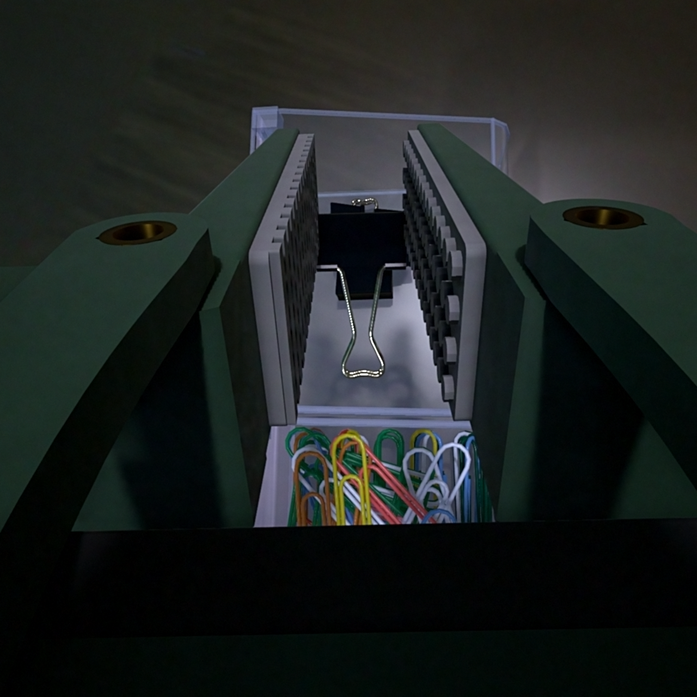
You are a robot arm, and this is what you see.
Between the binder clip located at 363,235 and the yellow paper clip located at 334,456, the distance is 7.4 cm.
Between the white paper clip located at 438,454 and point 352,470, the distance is 2.6 cm.
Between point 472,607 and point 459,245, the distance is 4.5 cm.
